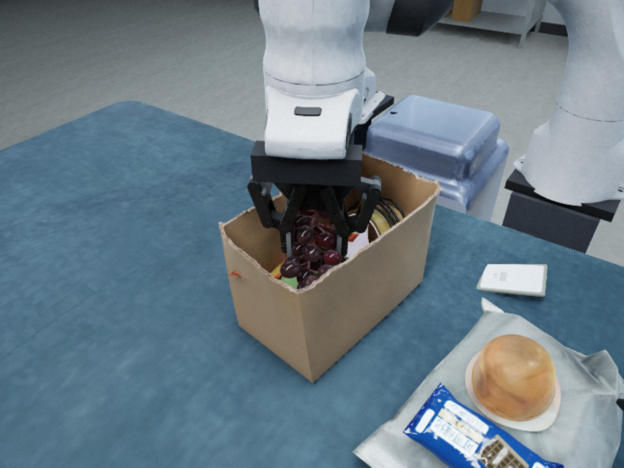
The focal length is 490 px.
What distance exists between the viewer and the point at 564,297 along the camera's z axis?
643 millimetres

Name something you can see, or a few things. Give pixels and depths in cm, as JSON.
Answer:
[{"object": "white rectangular block", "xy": [517, 279], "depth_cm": 65.1}, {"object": "brown cardboard box", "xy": [266, 301], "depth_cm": 50.5}, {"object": "orange jelly cup", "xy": [521, 376], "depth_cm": 43.2}]

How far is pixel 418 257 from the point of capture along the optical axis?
0.615 metres

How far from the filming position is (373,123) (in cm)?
99.7

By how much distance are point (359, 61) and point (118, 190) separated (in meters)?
0.602

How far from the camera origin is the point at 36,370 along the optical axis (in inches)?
22.30

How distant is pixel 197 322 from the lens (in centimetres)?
62.0

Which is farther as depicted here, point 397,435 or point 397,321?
point 397,321

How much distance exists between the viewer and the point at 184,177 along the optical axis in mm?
890

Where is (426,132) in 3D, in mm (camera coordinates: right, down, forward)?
(222, -197, 948)

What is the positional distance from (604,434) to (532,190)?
0.464 meters

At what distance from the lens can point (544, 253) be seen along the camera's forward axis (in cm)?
71.3

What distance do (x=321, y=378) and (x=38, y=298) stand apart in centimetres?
40.0

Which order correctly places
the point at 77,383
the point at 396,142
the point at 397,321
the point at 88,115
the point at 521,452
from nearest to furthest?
the point at 521,452 → the point at 77,383 → the point at 397,321 → the point at 396,142 → the point at 88,115

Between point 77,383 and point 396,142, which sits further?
point 396,142

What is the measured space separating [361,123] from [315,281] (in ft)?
2.119

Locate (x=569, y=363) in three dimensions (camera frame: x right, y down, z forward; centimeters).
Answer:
(25.9, 13.1, 49.1)

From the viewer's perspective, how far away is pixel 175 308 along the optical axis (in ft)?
2.095
